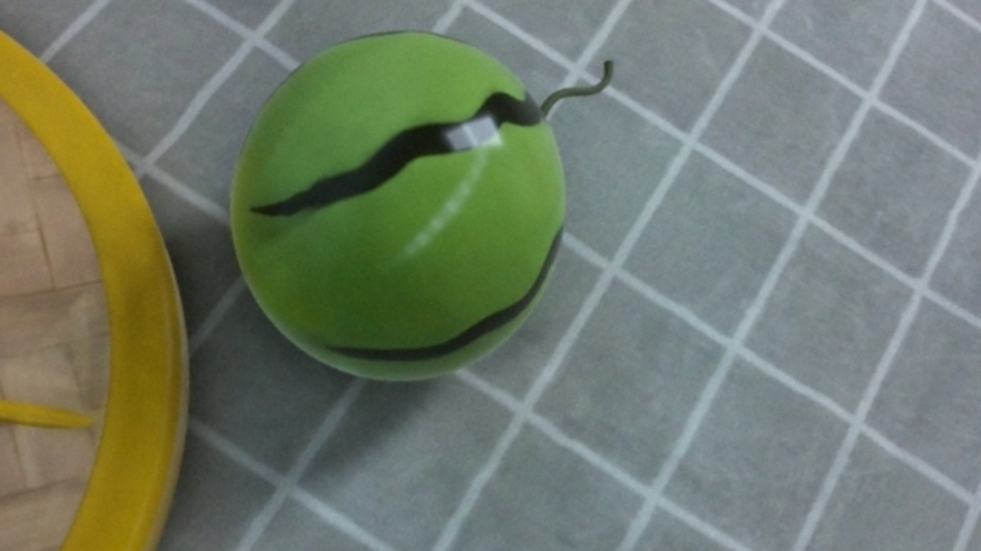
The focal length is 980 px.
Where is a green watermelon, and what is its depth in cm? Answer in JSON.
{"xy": [456, 174], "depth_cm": 18.3}
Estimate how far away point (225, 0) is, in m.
0.268
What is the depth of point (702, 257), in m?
0.269
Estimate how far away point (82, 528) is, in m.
0.204
